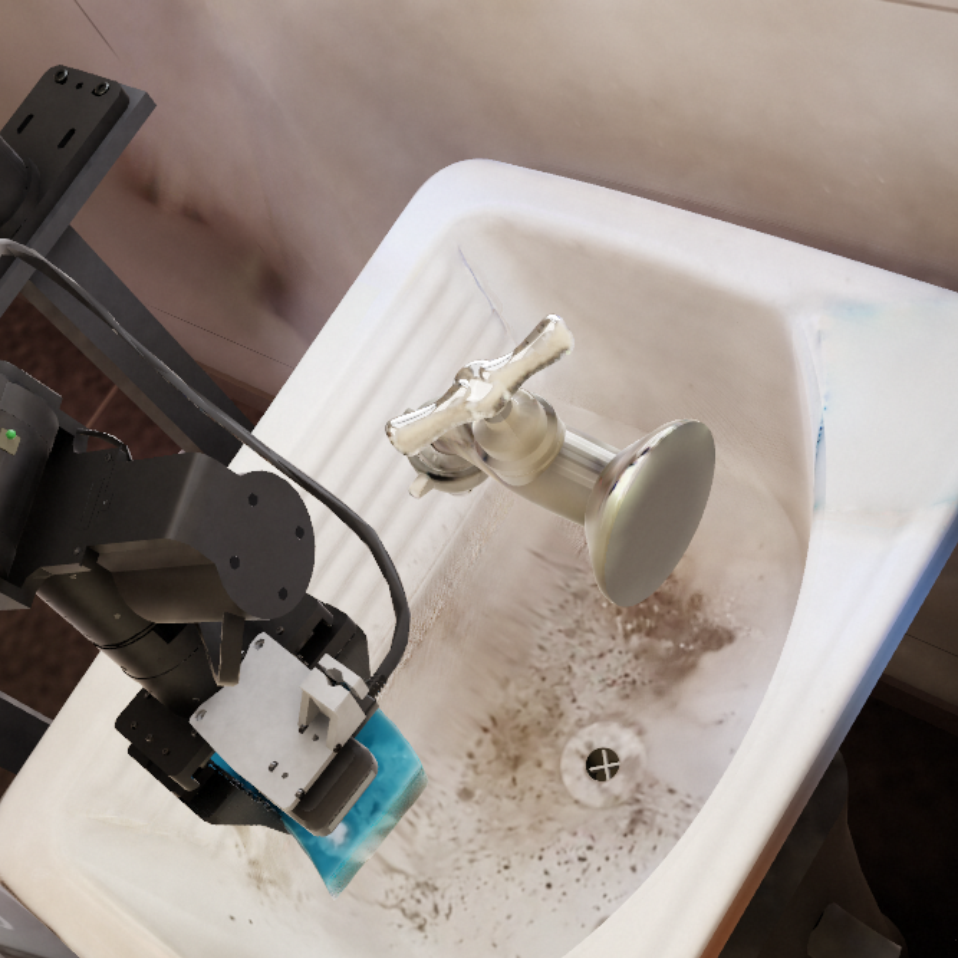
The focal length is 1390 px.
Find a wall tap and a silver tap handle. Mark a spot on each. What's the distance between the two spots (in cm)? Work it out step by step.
Wall tap: at (629, 504), depth ≈ 37.1 cm
Silver tap handle: at (468, 391), depth ≈ 36.8 cm
Difference in the image plane ≈ 5.3 cm
Depth difference = 37.1 − 36.8 = 0.3 cm
Straight-line distance = √(difference in the image plane² + depth difference²) = √(5.3² + 0.3²) = 5.3 cm
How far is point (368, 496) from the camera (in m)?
0.835
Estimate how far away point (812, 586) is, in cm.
66.6
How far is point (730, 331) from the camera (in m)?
0.773
